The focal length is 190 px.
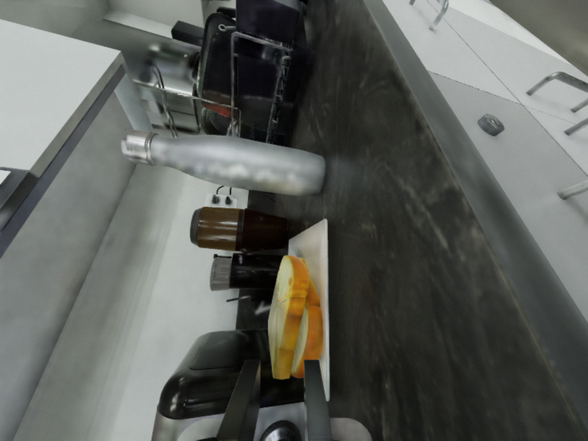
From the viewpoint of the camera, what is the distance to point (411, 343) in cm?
12.4

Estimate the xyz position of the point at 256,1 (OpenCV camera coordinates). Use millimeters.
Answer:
(-67, -385, 343)

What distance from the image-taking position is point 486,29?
43.6 centimetres

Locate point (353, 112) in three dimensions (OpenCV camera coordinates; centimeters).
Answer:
(6.9, -12.5, 22.6)

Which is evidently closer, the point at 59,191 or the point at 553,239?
the point at 553,239

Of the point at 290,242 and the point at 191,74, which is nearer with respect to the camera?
the point at 290,242

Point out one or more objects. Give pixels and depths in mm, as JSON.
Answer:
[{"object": "silver water bottle", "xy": [266, 161], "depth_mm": 259}, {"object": "bread slice", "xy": [283, 295], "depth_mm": 258}, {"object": "white plate", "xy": [315, 244], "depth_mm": 271}, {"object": "cupboard door", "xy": [544, 89], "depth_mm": 316}]

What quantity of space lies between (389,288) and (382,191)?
0.077 metres

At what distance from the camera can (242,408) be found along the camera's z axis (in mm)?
65

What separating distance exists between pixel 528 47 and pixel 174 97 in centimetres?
102.5

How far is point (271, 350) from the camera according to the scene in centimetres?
26.6

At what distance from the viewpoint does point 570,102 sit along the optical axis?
0.320 meters

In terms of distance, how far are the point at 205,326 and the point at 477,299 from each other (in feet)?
2.046

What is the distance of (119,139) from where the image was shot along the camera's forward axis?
0.603 m

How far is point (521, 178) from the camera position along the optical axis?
15.0cm

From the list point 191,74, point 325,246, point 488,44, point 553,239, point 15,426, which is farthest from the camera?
point 191,74

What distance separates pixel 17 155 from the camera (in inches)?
12.65

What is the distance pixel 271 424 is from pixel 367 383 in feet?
0.491
